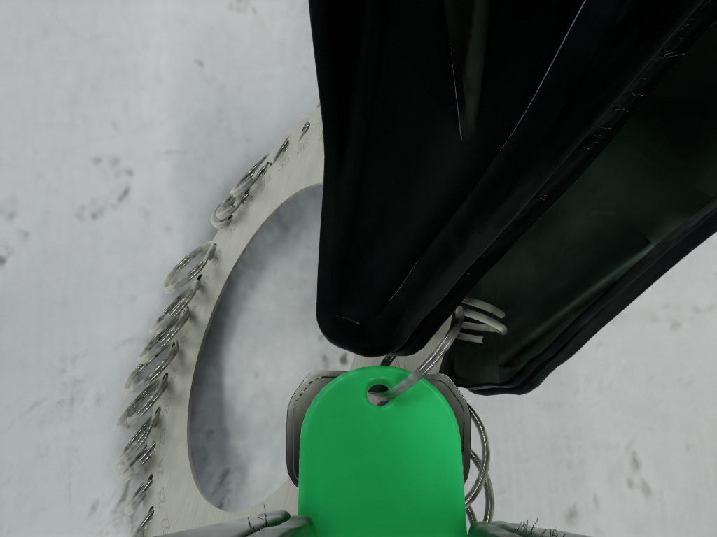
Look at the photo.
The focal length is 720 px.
Please tell me the depth of the grey round keyring at x=183, y=338 as seen from the camera. (in centimetres)
23.1
Please tell me the depth of the spot at x=647, y=83 as seen from the camera. (in centimetres)
8.5
Please tell me the depth of the spot at x=373, y=175 as seen from the camera. (in centimetres)
10.7
Please tell me the depth of the spot at x=371, y=319 as seen from the camera. (in centimetres)
10.2
Please tell me the depth of the spot at x=486, y=118 as seen from the camera. (in centimetres)
9.5
Please tell me the depth of the spot at x=671, y=169 as seen from the camera. (in centimetres)
11.2
What distance is the spot at x=491, y=93 from the camera at, in centimetres?
9.5
